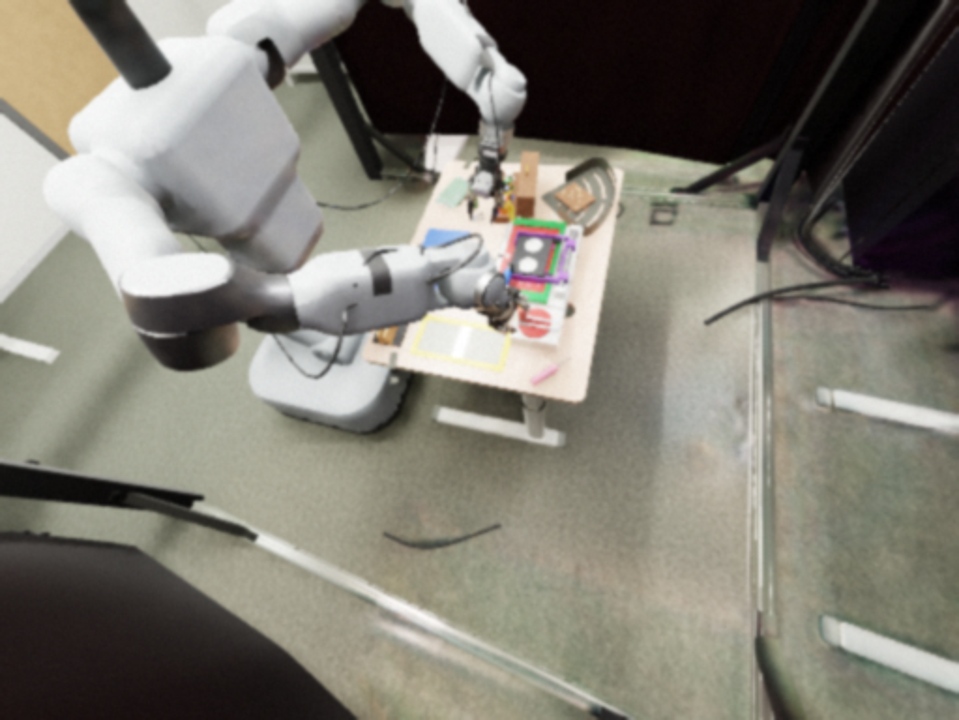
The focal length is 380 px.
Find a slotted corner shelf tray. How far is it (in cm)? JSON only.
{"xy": [590, 167], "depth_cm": 121.7}
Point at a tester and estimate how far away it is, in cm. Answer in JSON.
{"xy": [531, 330], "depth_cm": 93.6}
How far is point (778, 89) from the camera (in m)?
1.471
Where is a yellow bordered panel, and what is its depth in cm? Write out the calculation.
Location: (463, 342)
Edges: (417, 333), (509, 351)
Span in pixels = √((509 − 417)² + (351 − 333)²) = 94 px
Actual span ≈ 25.7 cm
Distance from the camera = focal length × actual span ÷ span in pixels = 380 × 25.7 ÷ 94 = 103.9 cm
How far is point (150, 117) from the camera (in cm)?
56.6
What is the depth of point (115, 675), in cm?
74.4
